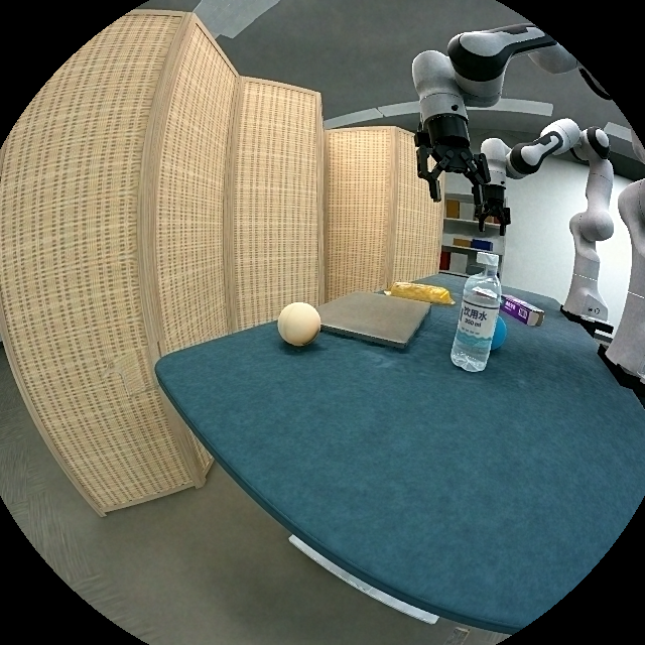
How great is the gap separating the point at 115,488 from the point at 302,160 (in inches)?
62.89

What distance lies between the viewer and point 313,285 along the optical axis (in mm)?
1310

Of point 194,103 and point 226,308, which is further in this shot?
point 226,308

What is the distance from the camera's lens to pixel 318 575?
0.497 metres

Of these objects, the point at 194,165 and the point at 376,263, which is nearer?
the point at 194,165

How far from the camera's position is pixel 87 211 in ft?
1.236

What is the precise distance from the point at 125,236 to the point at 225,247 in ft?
1.722

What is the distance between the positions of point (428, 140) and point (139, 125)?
69.5cm

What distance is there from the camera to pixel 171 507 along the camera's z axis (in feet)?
2.165

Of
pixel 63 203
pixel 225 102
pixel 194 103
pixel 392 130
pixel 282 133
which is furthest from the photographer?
pixel 392 130

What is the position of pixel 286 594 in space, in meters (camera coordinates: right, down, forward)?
(-0.106, 0.804, 0.427)

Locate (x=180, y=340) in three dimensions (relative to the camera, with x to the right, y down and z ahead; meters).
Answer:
(-0.450, 0.056, 0.714)

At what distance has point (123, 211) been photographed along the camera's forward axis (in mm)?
443

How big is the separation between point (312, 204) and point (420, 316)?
91.1 centimetres

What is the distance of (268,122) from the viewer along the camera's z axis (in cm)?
88.5

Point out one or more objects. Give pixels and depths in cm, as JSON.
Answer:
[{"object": "purple box", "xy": [513, 305], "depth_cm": 57.3}, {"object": "gray rectangular slab", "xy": [369, 325], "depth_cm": 43.1}, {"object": "clear plastic water bottle", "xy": [483, 318], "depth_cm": 27.6}]

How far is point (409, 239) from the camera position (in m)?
1.578

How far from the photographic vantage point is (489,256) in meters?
0.262
